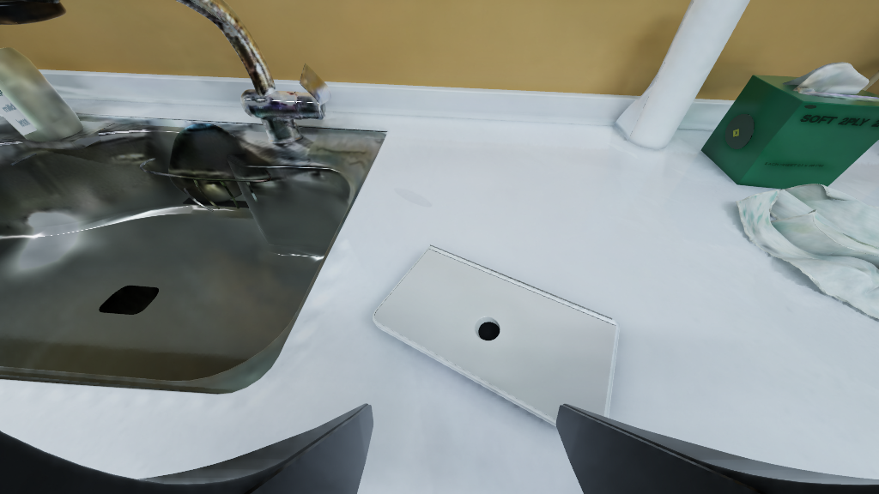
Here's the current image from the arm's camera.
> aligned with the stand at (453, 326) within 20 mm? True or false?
False.
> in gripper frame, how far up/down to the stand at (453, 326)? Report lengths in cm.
4 cm down.
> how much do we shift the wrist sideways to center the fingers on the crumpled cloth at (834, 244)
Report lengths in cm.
40 cm to the right.
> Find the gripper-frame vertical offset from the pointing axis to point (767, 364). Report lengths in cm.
8 cm down.
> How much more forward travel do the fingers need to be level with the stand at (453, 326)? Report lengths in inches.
4 in.
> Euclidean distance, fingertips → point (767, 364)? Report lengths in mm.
287 mm.
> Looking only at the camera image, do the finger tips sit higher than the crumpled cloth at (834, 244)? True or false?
False.
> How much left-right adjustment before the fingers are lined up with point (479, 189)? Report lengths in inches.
2 in to the right.
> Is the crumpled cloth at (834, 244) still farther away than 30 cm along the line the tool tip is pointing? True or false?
False.
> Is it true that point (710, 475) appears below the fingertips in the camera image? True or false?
True.
